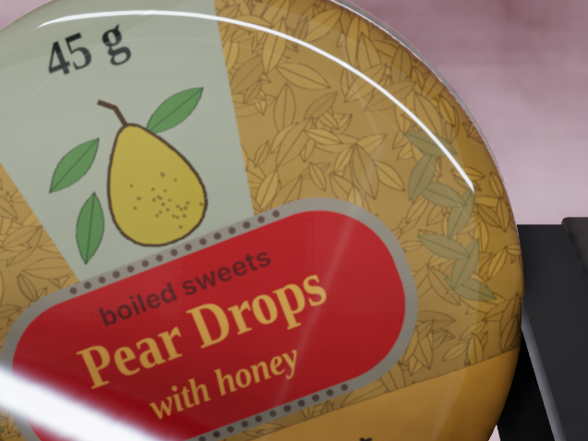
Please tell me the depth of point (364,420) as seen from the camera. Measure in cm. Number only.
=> 11.1
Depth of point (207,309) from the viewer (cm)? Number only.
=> 10.9
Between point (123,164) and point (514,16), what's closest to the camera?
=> point (123,164)
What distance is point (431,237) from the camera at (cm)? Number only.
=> 10.8
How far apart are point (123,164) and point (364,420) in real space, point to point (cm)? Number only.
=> 3.7
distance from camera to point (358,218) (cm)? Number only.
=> 10.7
